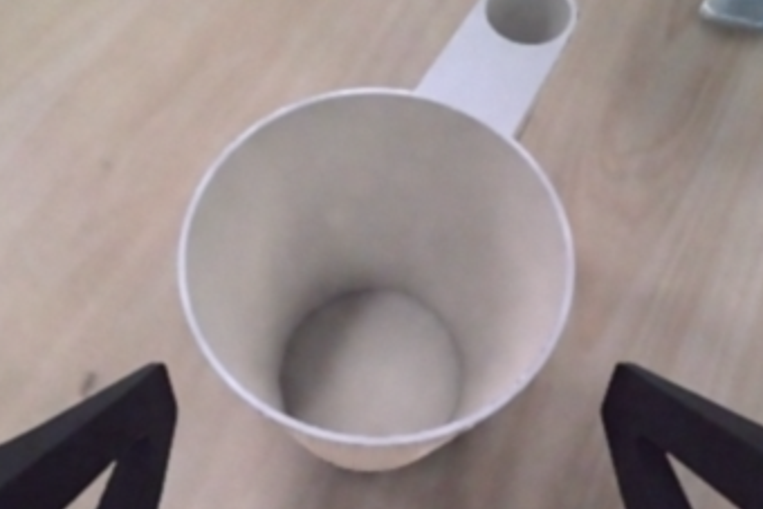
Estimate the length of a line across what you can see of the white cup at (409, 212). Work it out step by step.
Real span ~ 7.2 cm
Opposite edges: (338, 92), (516, 394)
Apparent span = sqrt((516 - 338)**2 + (394 - 92)**2) = 351 px
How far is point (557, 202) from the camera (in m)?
0.10
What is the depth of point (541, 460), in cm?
18.4
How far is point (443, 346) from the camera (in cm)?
19.5
